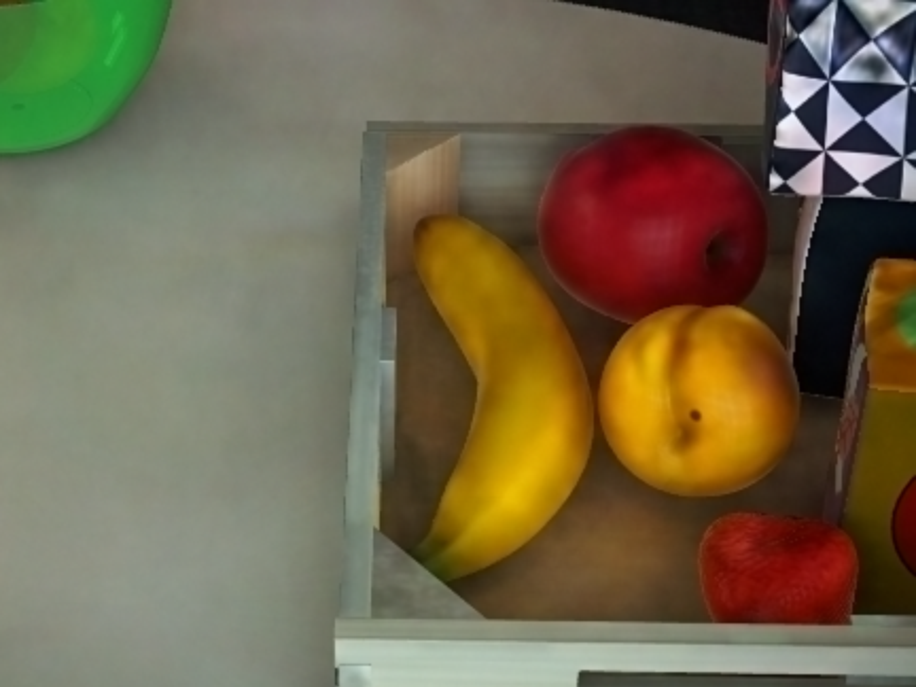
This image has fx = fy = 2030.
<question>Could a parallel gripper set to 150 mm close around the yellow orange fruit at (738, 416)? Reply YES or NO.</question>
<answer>YES</answer>
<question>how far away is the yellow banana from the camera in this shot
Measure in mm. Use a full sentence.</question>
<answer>The camera depth at the yellow banana is 608 mm.</answer>
